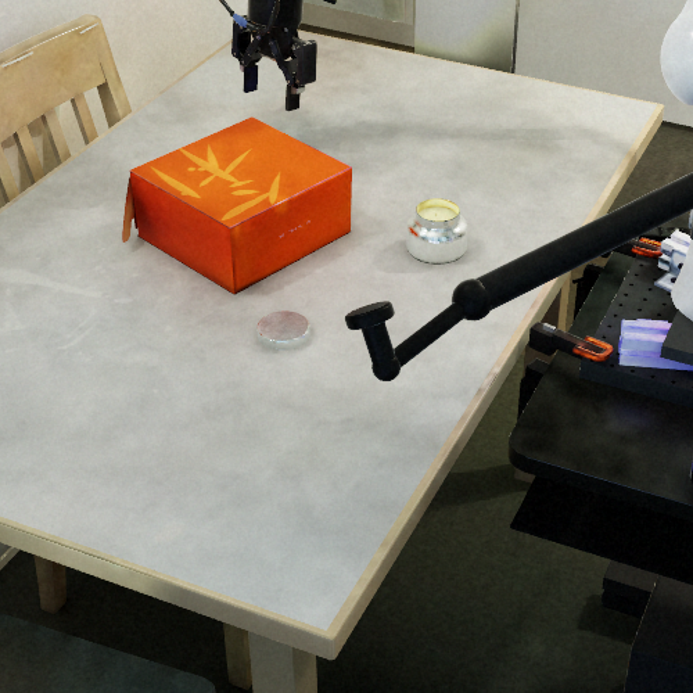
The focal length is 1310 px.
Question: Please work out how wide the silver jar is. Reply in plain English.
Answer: Probably around 0.08 metres.

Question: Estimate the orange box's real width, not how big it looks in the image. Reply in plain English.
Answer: That'd be about 0.27 metres.

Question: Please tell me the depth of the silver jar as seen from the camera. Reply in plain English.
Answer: It's about 1.71 metres away.

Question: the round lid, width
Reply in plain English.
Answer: It's about 0.06 metres across.

